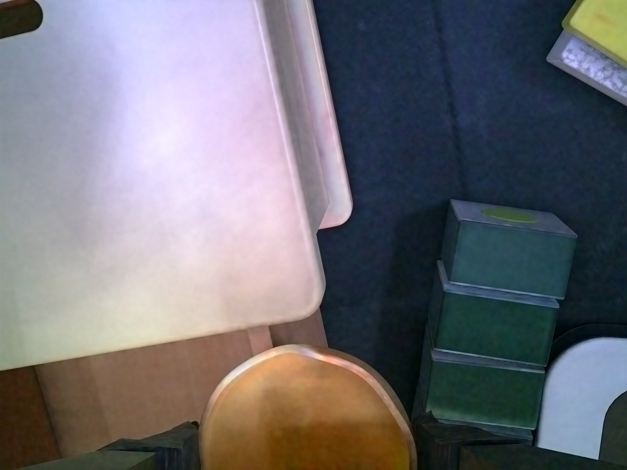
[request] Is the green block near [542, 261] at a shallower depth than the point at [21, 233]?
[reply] no
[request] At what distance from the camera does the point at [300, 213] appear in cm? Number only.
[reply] 15.6
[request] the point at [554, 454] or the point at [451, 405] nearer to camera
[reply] point at [554, 454]
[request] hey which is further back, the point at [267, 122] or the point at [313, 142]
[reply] point at [313, 142]
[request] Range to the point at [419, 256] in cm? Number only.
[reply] 26.8
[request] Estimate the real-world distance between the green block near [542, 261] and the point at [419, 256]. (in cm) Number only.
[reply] 5.2
